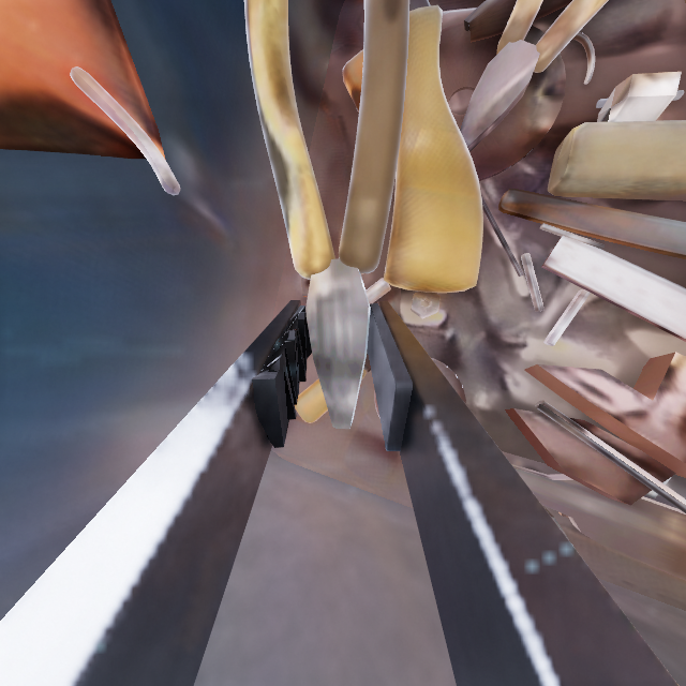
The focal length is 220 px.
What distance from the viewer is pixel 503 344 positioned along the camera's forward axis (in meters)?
0.12

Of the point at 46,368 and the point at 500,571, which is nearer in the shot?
the point at 500,571

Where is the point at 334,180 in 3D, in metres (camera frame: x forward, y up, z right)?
(0.149, 0.109, -0.005)

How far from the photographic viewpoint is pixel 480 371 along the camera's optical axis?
11.7 centimetres

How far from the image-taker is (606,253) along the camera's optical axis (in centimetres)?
10.5

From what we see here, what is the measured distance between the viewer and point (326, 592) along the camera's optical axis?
79 mm

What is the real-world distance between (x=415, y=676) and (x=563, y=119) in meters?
0.24

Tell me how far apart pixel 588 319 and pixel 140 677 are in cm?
16.7

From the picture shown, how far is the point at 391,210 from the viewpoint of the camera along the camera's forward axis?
0.14 m

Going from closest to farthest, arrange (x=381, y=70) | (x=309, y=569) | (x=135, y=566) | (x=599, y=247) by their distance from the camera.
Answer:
1. (x=135, y=566)
2. (x=381, y=70)
3. (x=309, y=569)
4. (x=599, y=247)

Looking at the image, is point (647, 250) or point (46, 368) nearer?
point (46, 368)

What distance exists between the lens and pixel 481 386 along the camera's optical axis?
0.12 meters

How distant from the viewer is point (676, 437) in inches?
3.28

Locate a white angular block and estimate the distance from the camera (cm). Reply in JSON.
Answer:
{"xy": [660, 88], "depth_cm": 9.2}

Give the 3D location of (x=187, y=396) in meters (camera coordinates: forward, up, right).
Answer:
(0.117, -0.028, -0.083)

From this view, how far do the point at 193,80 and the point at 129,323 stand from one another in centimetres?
10.7

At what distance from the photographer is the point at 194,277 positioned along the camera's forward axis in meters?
0.11

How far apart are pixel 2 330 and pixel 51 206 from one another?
0.04 metres
